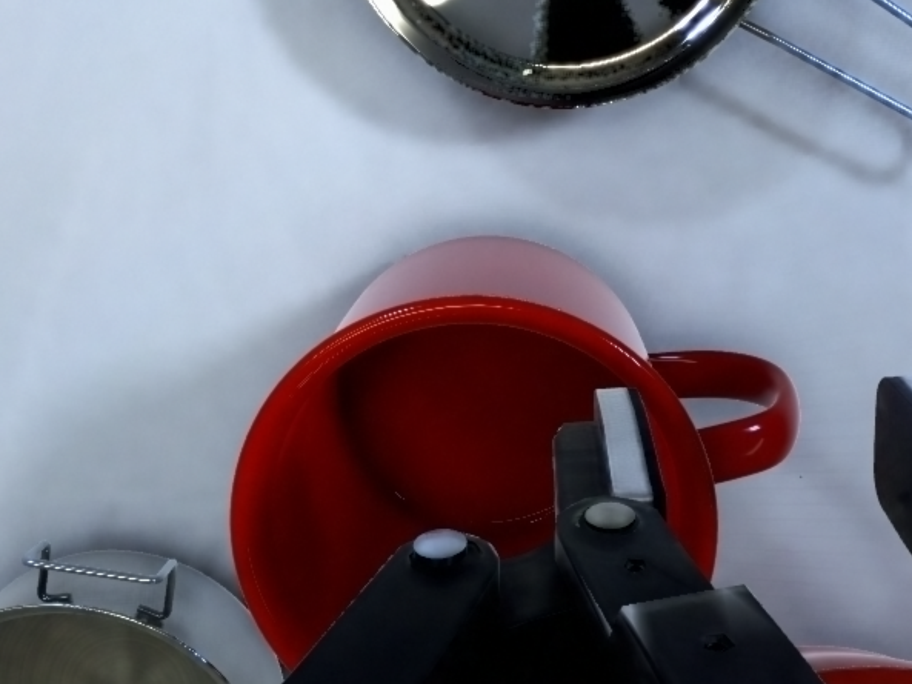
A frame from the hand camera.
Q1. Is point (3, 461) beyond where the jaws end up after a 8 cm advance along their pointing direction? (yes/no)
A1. yes

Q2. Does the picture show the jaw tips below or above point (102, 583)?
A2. above

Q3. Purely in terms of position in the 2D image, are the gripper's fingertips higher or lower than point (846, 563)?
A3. higher

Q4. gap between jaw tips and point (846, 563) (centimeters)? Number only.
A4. 14.3

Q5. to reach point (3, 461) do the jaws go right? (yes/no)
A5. no

